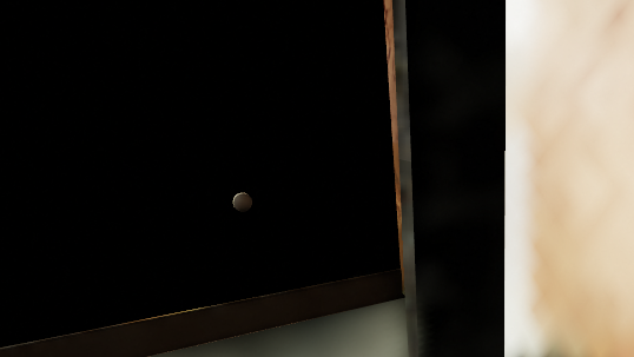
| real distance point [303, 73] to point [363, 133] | 17.8 centimetres |
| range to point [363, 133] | 95.8 centimetres |
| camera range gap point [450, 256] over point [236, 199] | 19.3 centimetres |
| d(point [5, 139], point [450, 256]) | 92.5 centimetres |
